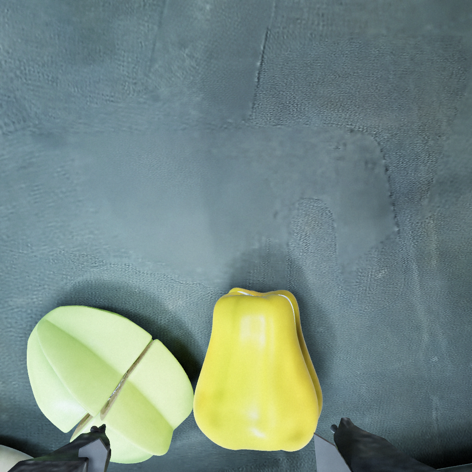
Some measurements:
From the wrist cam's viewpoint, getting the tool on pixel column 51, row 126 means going up.
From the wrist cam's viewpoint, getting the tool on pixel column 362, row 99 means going up.
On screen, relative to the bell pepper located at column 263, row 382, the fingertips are lower.
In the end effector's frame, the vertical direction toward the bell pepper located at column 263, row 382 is down.
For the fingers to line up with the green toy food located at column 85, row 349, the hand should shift 5.6 cm left.
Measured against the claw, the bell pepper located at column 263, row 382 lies right.
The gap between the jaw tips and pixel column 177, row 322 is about 8.4 cm.
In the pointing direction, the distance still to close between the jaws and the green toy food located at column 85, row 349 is 5.5 cm.
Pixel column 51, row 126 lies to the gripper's left.
